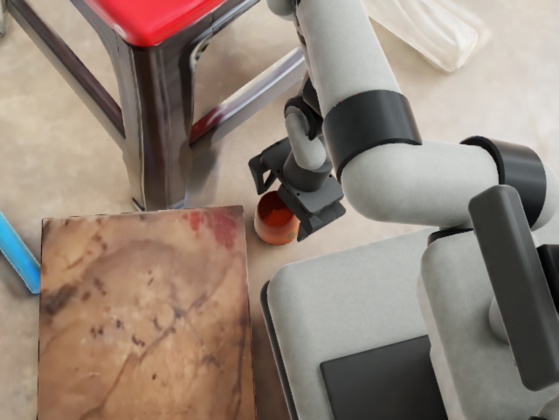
(1) Pixel (168, 160) and pixel (165, 406): distance? Answer in feet.
Solution: 1.0ft
(2) Which lies at the greater depth: pixel (165, 406) or pixel (522, 195)?
Solution: Pixel (165, 406)
(3) Find the real distance, not the image one, between pixel (240, 406) and pixel (93, 86). Answer in feet.
Solution: 1.5ft
(4) Does the gap between the lens and pixel (240, 406) exceed 3ft? Reply YES or NO.
Solution: YES
(5) What depth does the camera see pixel (93, 86) at? Answer in feet.
Solution: 7.0ft
